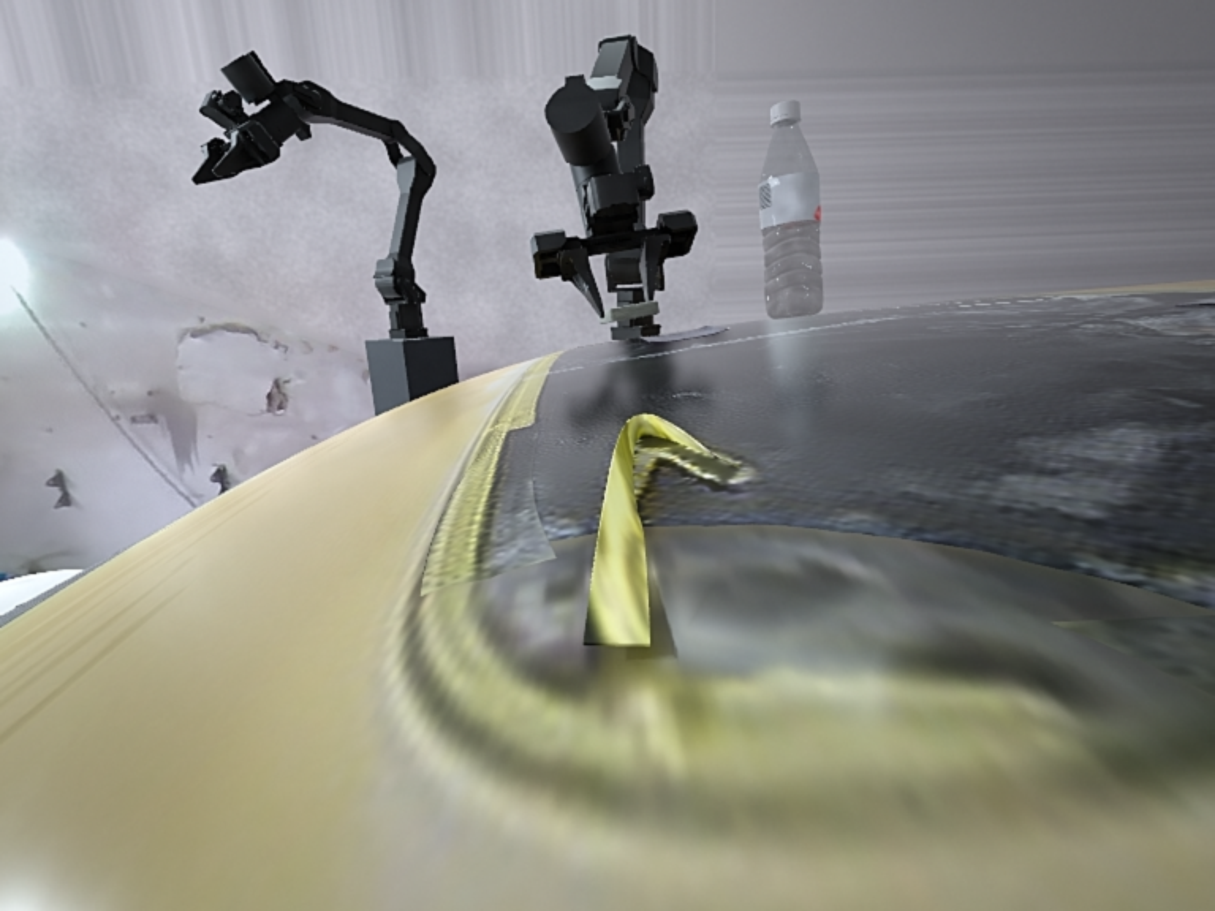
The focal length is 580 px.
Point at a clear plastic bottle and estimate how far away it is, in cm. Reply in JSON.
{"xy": [785, 201], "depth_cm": 62.6}
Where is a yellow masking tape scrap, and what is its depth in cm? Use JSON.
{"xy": [627, 592], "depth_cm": 12.0}
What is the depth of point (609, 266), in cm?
91.4
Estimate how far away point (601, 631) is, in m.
0.107
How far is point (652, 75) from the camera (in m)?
0.839
